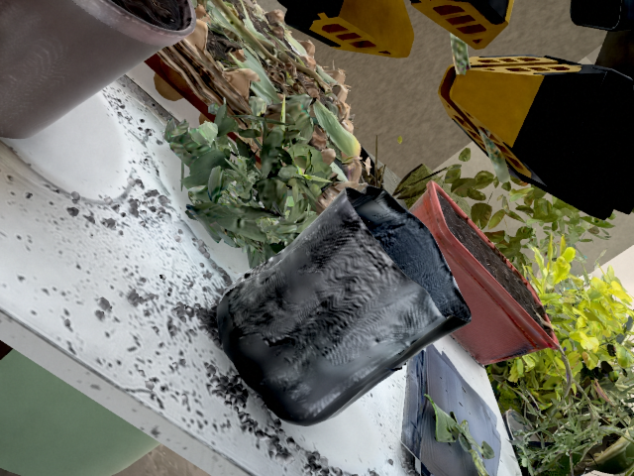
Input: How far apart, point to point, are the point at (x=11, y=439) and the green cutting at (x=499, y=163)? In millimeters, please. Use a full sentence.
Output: Taking depth into account, the point at (x=11, y=439) and the green cutting at (x=499, y=163) are 549 millimeters apart.
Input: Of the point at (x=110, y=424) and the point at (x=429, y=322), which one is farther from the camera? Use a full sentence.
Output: Of the point at (x=429, y=322) and the point at (x=110, y=424), the one sitting further away is the point at (x=110, y=424).
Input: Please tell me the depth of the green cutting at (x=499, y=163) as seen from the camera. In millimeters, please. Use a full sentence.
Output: The distance from the camera to the green cutting at (x=499, y=163) is 388 millimeters.
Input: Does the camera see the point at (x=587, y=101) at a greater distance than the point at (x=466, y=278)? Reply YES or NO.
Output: NO
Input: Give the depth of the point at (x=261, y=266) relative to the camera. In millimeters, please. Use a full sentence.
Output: The point at (x=261, y=266) lies at roughly 481 millimeters from the camera.
